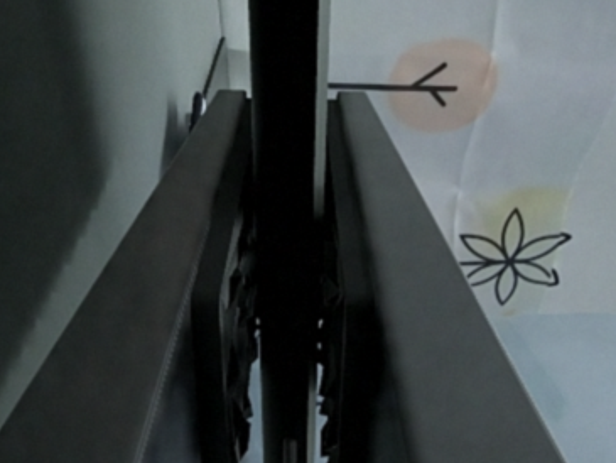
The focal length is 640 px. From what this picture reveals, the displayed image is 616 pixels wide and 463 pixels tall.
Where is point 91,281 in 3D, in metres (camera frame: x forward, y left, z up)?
(0.238, 0.081, -0.019)

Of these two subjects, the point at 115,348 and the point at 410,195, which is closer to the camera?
the point at 115,348

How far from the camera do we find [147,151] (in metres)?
0.334

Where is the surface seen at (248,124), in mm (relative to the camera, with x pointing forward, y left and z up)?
(77, 7, 13)

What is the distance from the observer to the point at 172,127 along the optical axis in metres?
0.405

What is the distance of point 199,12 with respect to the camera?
530mm

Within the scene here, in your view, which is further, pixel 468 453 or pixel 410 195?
pixel 410 195

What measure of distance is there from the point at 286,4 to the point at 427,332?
0.026m

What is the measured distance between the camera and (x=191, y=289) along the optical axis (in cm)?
4.3

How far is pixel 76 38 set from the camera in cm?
22.7

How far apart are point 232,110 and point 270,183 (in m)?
0.027

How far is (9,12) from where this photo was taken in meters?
0.173

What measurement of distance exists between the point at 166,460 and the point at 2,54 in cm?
16.3

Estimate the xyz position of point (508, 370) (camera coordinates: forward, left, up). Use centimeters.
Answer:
(3.5, -1.1, -0.8)

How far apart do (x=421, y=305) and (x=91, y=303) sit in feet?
0.069

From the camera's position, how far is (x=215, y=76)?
57.2cm

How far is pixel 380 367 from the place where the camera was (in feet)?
0.130

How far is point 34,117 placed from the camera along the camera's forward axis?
188 millimetres

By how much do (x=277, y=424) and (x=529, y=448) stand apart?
45 mm

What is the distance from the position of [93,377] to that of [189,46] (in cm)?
47.1
